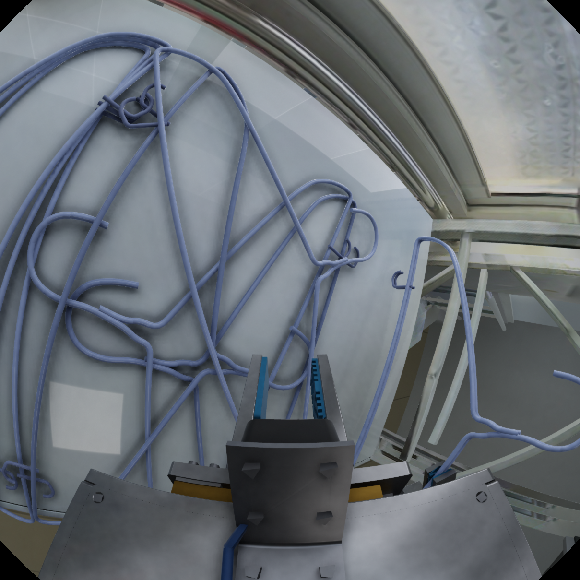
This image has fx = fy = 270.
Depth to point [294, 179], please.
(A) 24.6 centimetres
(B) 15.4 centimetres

A

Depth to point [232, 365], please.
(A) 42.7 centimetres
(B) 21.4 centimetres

B

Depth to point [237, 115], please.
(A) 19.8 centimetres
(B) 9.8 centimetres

A

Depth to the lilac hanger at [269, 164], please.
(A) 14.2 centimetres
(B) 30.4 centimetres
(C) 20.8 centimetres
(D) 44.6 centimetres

C

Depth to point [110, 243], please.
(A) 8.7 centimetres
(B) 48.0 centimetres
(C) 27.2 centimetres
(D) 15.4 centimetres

D

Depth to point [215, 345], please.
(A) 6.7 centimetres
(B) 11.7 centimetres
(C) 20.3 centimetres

C

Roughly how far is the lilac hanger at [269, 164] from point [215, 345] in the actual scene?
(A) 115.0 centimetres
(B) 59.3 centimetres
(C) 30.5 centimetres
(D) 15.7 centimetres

D

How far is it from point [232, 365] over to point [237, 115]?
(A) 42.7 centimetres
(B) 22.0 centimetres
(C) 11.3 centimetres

B

